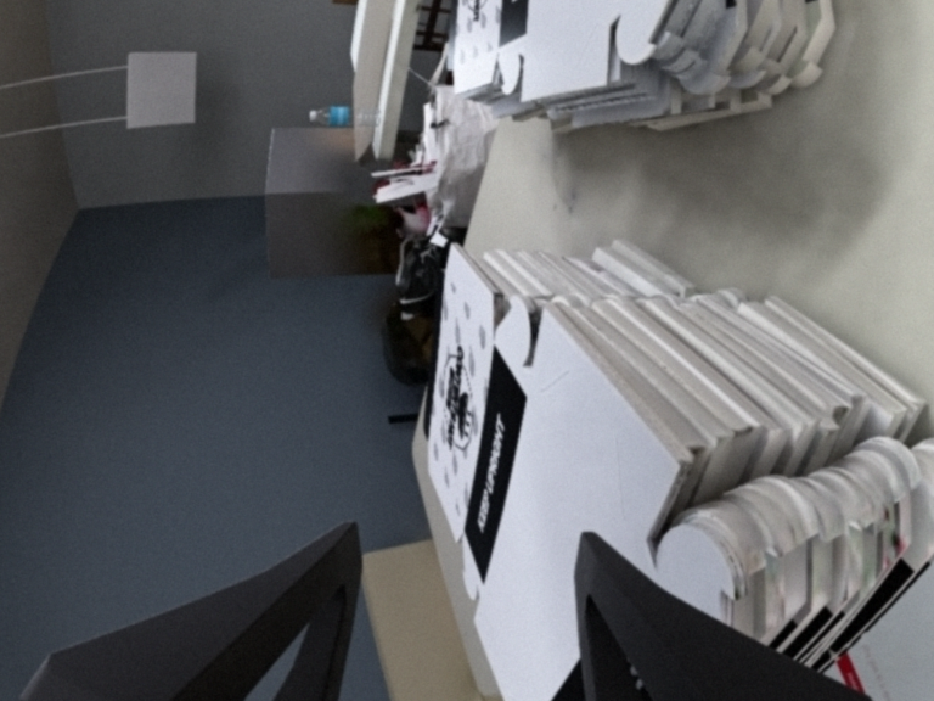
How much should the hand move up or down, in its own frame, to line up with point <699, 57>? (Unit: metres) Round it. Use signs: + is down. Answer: -0.14
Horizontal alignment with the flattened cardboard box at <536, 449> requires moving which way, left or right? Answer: right
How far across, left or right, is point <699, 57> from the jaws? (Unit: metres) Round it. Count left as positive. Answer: -0.11
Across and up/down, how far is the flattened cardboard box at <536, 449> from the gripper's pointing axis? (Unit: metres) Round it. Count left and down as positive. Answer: (-0.03, 0.04)
